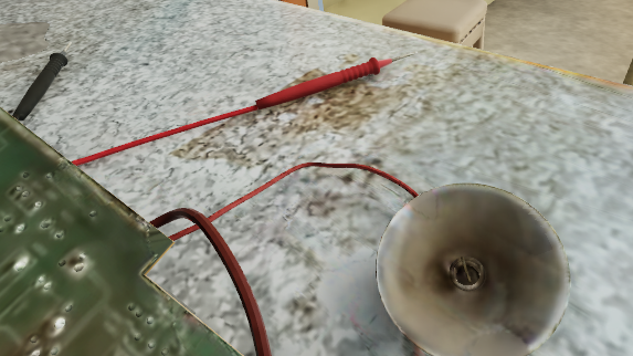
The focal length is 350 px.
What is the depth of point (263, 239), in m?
0.16
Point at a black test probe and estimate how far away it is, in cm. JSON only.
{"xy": [44, 82], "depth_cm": 28.4}
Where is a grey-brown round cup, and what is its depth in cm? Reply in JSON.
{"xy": [486, 267], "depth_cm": 12.4}
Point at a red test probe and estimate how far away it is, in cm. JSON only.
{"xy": [377, 65], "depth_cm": 25.7}
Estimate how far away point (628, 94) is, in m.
0.22
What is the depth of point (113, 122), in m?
0.25
